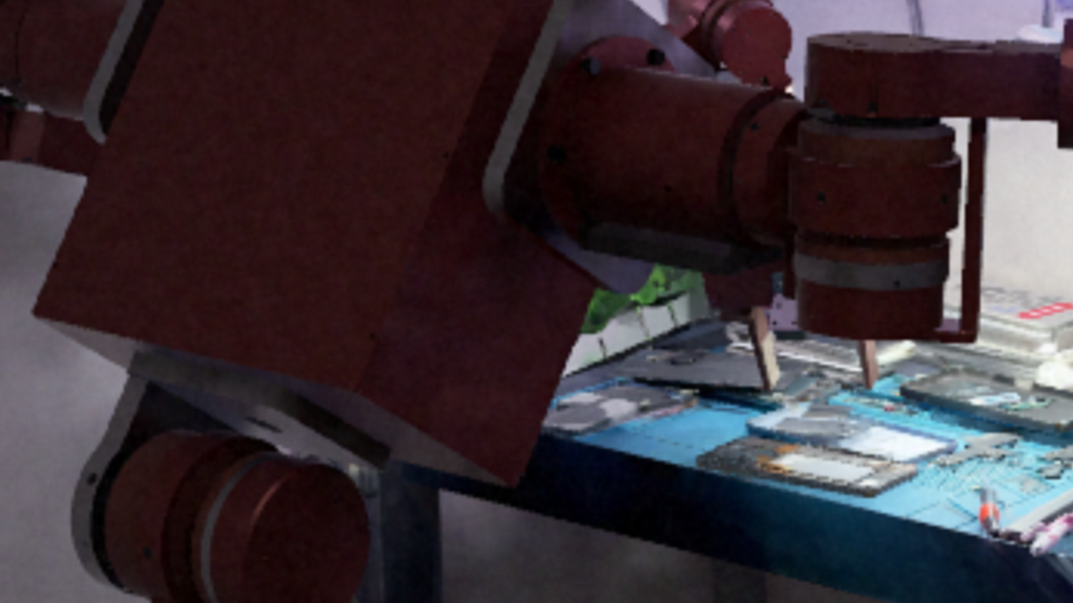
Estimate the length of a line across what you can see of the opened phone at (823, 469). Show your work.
Physical size: about 16.1 cm
Opposite edges: (705, 451), (908, 482)
Size in pixels = sqrt((908 - 705)^2 + (482 - 451)^2) = 205 px
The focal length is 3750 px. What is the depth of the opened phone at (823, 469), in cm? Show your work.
Depth = focal length * physical size / size in pixels = 3750 * 16.1 / 205 = 294.5 cm
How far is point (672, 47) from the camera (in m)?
2.267
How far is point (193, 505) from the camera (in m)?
2.251
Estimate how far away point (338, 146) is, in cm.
224.0
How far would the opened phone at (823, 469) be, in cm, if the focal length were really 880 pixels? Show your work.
Depth = focal length * physical size / size in pixels = 880 * 16.1 / 205 = 69.1 cm
